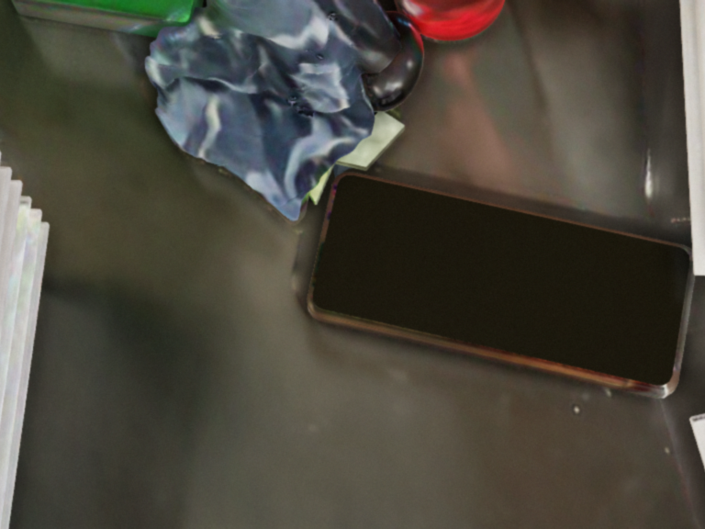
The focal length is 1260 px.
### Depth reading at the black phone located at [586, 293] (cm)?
The depth of the black phone located at [586, 293] is 67.5 centimetres.

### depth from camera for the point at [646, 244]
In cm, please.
The estimated depth of the point at [646, 244] from the camera is 68.3 centimetres.

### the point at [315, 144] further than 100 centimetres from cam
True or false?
false

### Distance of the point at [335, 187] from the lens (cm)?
In this image, the depth of the point at [335, 187] is roughly 69.8 centimetres.

